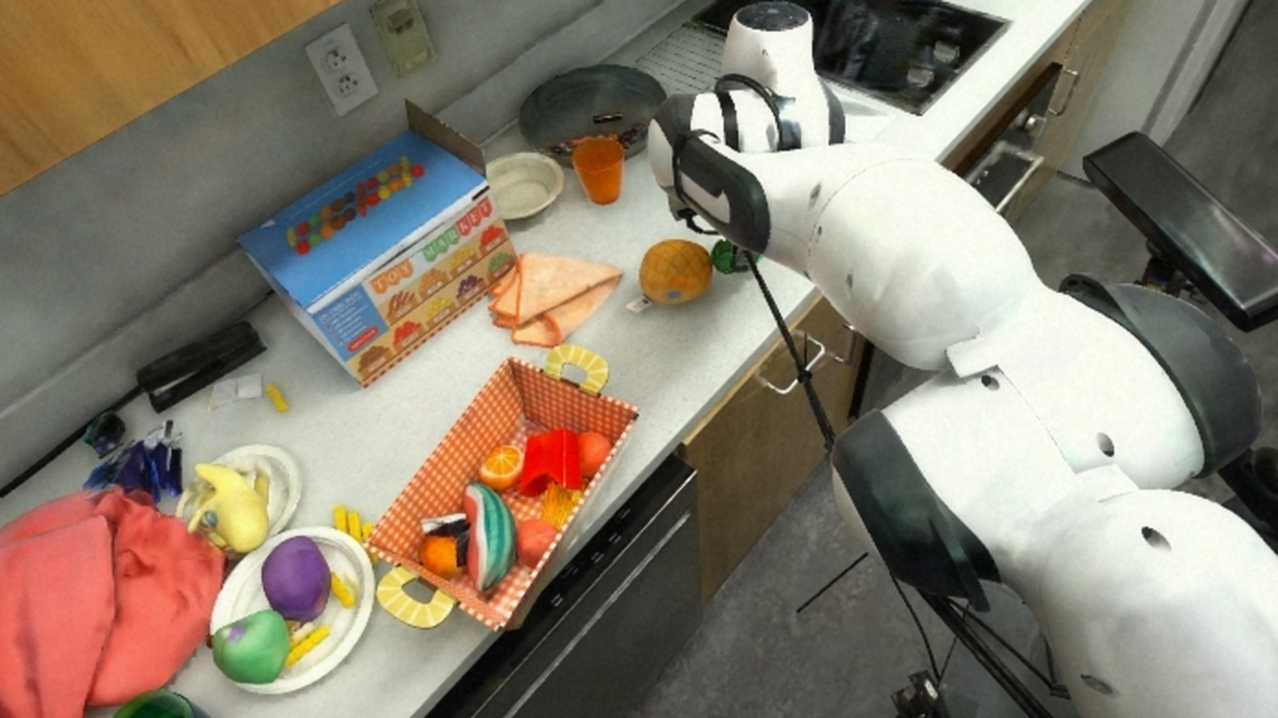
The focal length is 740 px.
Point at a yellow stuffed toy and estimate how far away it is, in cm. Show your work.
Location: (218, 503)
Opposite edges: (224, 546), (227, 467)
Size in the image = √((227 − 224)² + (546 − 467)²) = 79 px
Actual size ≈ 9.0 cm
Distance = focal length × actual size / size in the image = 740 × 9.0 / 79 = 84.3 cm
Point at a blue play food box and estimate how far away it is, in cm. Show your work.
Location: (413, 260)
Opposite edges: (298, 318), (485, 163)
Size in the image = √((485 − 298)² + (318 − 163)²) = 243 px
Actual size ≈ 30.5 cm
Distance = focal length × actual size / size in the image = 740 × 30.5 / 243 = 92.9 cm
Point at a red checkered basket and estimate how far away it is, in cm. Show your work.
Location: (433, 481)
Opposite edges: (409, 625), (609, 368)
Size in the image = √((609 − 409)² + (625 − 368)²) = 326 px
Actual size ≈ 33.0 cm
Distance = focal length × actual size / size in the image = 740 × 33.0 / 326 = 74.9 cm
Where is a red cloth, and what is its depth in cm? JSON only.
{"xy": [23, 639], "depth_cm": 73.9}
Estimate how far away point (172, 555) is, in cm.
84.1
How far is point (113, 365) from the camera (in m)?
1.00
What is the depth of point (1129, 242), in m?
2.09
